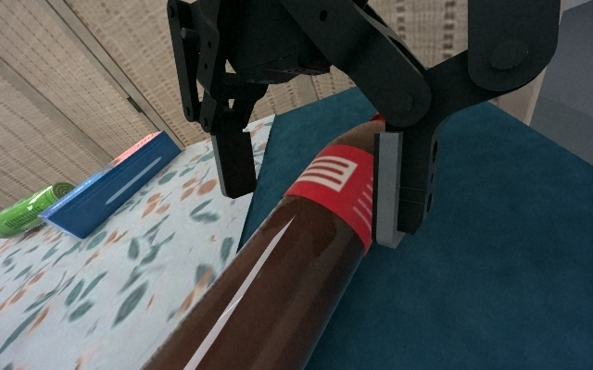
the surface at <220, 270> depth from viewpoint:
17.2cm
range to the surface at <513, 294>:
9.9cm
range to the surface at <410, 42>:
31.9cm
